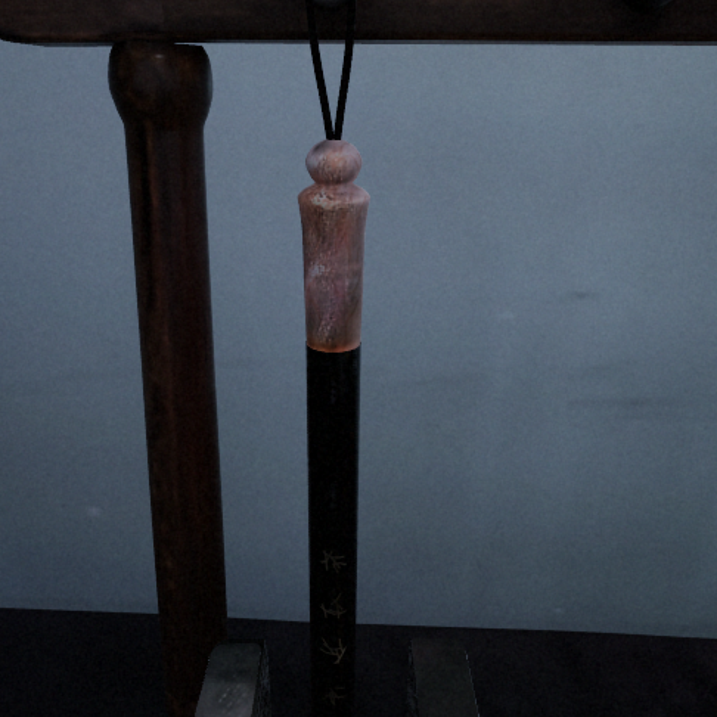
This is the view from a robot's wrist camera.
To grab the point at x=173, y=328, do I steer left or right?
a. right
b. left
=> b
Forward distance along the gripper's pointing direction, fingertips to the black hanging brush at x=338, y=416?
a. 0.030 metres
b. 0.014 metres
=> b
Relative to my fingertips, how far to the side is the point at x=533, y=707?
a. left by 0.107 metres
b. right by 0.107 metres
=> b
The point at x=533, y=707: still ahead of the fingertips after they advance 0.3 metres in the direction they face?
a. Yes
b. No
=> b
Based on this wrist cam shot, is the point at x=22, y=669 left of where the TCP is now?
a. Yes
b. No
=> a
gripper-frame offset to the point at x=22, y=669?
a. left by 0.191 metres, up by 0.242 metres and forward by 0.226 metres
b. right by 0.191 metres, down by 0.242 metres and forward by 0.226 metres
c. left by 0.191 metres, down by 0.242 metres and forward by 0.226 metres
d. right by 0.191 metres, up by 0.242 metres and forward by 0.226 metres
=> c
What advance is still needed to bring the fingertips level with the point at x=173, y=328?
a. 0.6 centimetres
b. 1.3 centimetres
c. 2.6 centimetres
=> c
